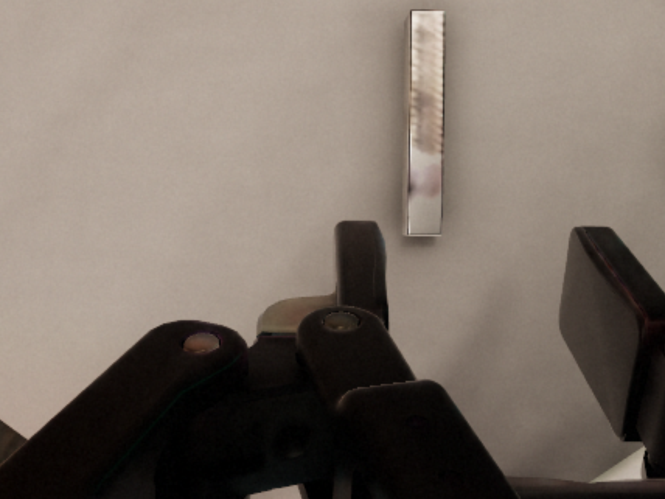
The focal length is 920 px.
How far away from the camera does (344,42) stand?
0.806 feet

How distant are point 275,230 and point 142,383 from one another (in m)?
0.140

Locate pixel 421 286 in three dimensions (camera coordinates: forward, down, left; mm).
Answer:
(249, 10, -24)

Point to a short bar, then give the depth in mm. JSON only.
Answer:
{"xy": [421, 176], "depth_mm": 236}

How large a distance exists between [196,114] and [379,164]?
0.050 meters

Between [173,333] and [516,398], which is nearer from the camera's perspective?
[173,333]

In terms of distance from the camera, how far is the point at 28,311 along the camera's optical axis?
0.801 ft

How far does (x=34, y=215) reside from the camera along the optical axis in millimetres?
243

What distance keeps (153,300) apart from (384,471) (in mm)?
165

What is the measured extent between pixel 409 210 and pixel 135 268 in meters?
0.074

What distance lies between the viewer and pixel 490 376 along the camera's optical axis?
25.0 cm

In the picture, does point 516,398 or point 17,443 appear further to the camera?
point 17,443

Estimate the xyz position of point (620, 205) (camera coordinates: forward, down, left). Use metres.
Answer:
(0.250, -0.012, -0.078)

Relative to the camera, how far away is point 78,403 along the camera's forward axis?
0.339 ft

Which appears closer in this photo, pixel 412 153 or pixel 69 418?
pixel 69 418

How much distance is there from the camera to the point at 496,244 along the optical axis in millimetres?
249

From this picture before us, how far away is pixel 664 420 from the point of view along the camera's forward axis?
0.129 metres

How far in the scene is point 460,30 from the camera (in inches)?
9.73
